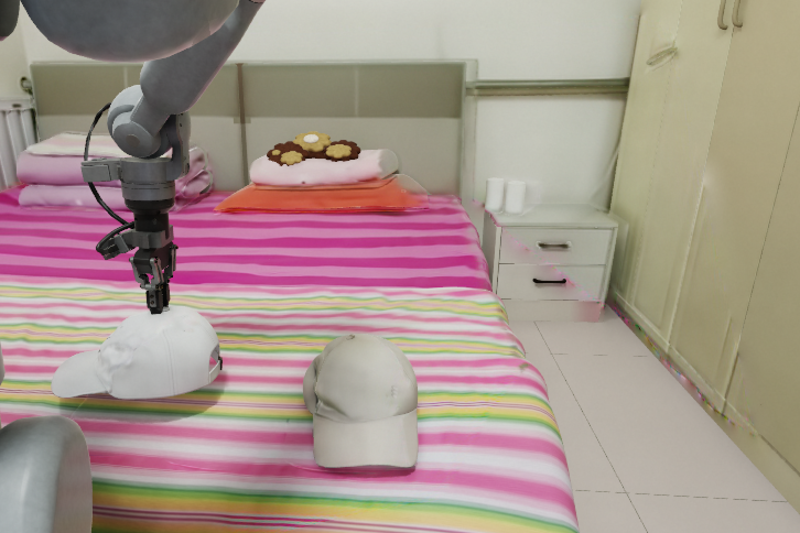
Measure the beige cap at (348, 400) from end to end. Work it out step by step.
Actual span: about 18.1 cm
Edge pixels: (304, 400), (417, 400)
Span in pixels = 417 - 304 = 113 px
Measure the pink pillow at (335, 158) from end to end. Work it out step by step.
Actual span: about 56.5 cm
Edge pixels: (258, 158), (396, 158)
Span in pixels = 396 - 258 = 138 px
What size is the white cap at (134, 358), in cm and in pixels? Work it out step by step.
Actual span: about 27.6 cm
Edge pixels: (52, 376), (218, 341)
Span in pixels = sqrt((218 - 52)^2 + (376 - 341)^2) = 170 px
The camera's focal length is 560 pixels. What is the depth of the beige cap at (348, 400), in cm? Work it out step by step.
Depth = focal length * actual span / span in pixels = 560 * 18.1 / 113 = 89.7 cm
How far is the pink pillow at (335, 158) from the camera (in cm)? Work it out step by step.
Depth = focal length * actual span / span in pixels = 560 * 56.5 / 138 = 229.3 cm
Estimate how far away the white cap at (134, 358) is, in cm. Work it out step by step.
Depth = focal length * actual span / span in pixels = 560 * 27.6 / 170 = 90.9 cm
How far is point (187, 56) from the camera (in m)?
0.654
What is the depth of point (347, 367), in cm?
84.0
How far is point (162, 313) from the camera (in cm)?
87.2
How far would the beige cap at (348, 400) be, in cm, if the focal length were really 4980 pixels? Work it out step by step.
Depth = focal length * actual span / span in pixels = 4980 * 18.1 / 113 = 797.7 cm
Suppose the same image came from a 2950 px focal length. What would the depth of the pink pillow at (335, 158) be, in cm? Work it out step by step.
Depth = focal length * actual span / span in pixels = 2950 * 56.5 / 138 = 1207.8 cm
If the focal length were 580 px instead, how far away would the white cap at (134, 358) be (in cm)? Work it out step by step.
Depth = focal length * actual span / span in pixels = 580 * 27.6 / 170 = 94.2 cm
